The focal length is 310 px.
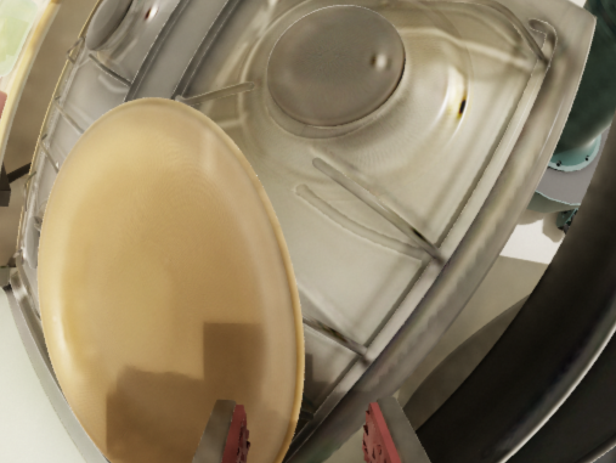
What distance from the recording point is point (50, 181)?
293 mm

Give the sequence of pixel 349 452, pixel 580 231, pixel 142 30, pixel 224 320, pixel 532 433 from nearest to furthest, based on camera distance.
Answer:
pixel 532 433, pixel 580 231, pixel 224 320, pixel 142 30, pixel 349 452

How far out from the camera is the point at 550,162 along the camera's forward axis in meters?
0.558

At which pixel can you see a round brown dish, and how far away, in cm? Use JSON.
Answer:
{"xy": [139, 367], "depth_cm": 16.9}

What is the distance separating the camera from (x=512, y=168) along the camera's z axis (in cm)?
12.0

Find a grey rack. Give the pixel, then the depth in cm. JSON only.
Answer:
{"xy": [326, 168], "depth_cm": 12.5}

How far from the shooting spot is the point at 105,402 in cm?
17.6

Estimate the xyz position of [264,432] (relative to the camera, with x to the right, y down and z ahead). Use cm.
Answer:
(-1.8, 8.5, 11.3)

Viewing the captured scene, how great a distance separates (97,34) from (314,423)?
37.1 centimetres

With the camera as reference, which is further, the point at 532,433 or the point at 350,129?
the point at 350,129

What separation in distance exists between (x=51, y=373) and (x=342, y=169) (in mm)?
409

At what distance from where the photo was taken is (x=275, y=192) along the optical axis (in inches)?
6.57

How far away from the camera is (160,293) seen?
161 millimetres

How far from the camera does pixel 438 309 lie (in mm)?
131

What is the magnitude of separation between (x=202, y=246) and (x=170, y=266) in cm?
2.6

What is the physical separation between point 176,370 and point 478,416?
6.01 inches

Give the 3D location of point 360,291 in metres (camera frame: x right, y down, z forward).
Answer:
(0.025, 0.028, 0.148)

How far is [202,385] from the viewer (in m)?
0.148

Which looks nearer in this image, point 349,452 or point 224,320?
point 224,320
